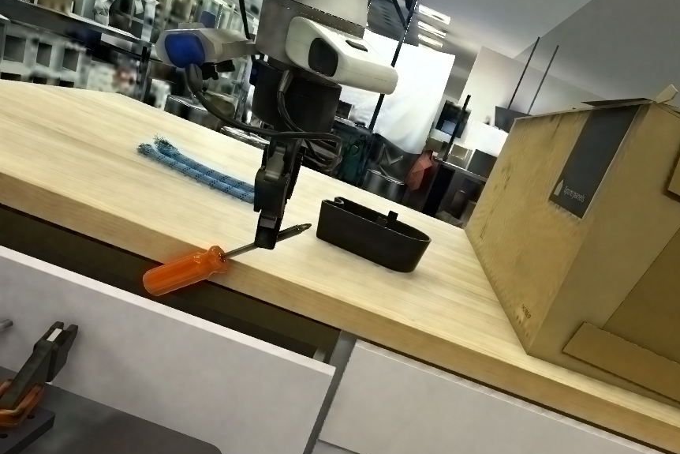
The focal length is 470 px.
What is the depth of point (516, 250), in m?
0.794
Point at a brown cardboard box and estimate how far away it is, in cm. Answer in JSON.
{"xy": [637, 217], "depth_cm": 56.1}
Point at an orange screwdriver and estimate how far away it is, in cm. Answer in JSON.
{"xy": [170, 279], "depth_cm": 49.2}
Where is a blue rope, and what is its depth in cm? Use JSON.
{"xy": [174, 164], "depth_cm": 76.9}
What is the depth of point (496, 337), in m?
0.619
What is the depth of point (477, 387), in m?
0.561
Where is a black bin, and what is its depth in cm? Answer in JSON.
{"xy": [386, 231], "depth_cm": 69.4}
